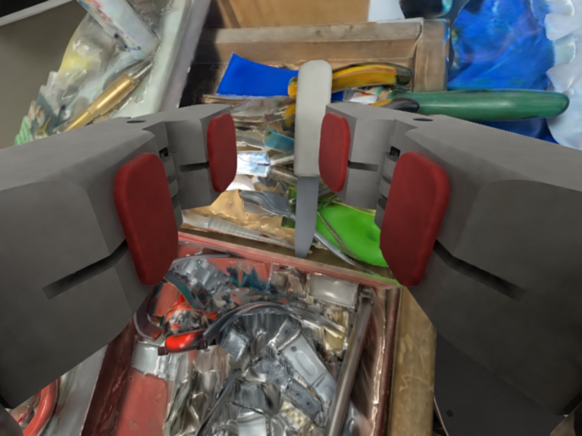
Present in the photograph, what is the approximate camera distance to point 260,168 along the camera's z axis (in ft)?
0.767

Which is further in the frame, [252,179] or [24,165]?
[252,179]

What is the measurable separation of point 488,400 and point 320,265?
2.293 feet

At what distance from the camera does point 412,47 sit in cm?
25.5

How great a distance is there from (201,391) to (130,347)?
72 millimetres

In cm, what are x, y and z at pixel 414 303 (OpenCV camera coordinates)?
(8.3, 5.9, 19.5)

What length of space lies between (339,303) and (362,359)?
0.039 meters

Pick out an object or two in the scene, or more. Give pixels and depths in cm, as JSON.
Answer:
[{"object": "red tray", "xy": [255, 256], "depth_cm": 21.1}, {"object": "white handled knife", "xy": [308, 99], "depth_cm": 20.4}]

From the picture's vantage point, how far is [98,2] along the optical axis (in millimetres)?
174

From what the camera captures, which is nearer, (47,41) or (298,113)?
(298,113)

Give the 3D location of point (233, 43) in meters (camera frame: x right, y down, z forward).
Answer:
(-0.061, -0.178, 0.274)

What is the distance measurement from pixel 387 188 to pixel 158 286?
0.212 m

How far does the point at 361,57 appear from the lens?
10.70 inches

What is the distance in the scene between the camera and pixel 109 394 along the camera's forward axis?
0.206 metres

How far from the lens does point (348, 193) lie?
0.111 meters

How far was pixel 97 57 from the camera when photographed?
0.213 metres

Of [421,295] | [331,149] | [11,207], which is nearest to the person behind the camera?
[11,207]

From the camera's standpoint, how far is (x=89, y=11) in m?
0.179
